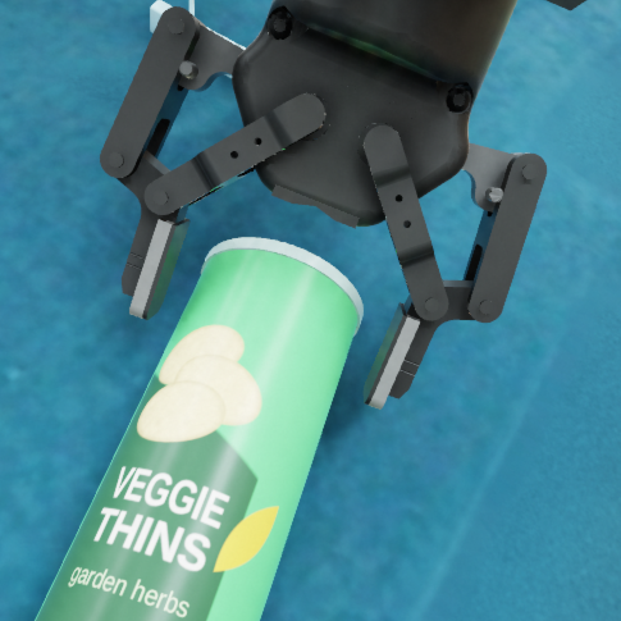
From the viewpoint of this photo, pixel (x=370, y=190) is 237 mm away.
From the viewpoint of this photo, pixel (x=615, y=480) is 314 mm away.
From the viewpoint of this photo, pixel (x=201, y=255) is 327 mm away.
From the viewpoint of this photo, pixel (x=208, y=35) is 235 mm away.
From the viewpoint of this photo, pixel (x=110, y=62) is 372 mm away.
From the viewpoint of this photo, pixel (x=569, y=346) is 344 mm away.
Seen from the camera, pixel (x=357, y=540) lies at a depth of 278 mm.
